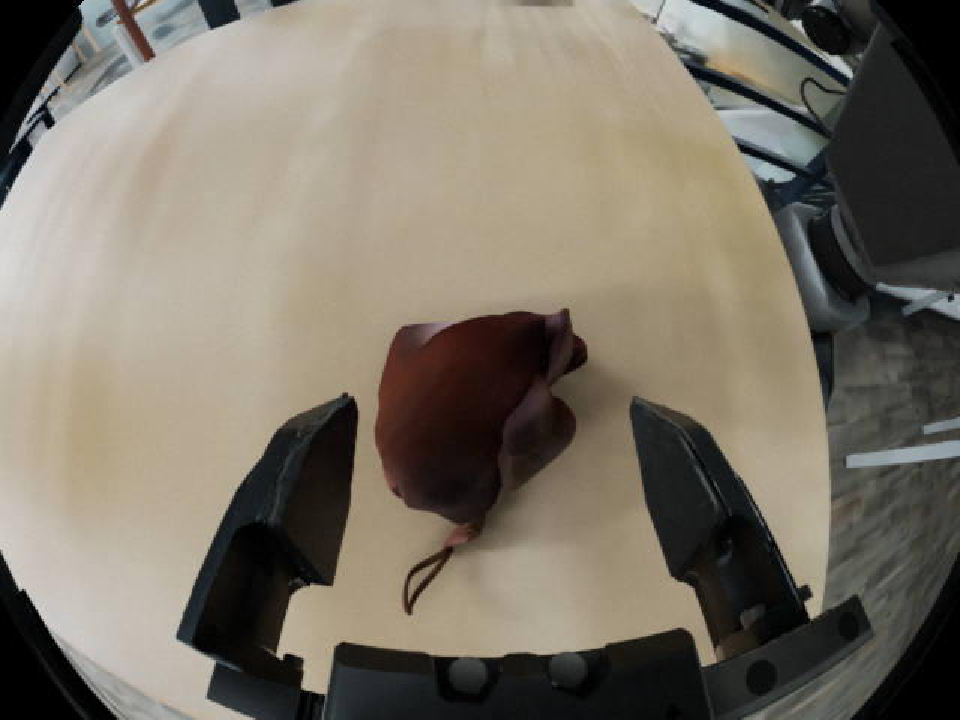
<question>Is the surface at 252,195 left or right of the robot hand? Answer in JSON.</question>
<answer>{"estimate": "left"}</answer>
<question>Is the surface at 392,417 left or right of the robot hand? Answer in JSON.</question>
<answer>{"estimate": "left"}</answer>
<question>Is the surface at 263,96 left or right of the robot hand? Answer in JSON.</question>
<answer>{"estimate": "left"}</answer>
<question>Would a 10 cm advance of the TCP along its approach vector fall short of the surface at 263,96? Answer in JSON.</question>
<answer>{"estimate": true}</answer>
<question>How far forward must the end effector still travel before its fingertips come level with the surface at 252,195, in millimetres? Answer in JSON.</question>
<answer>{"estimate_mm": 153}</answer>
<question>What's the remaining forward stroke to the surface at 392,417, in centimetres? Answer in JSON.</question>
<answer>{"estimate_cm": 1}</answer>
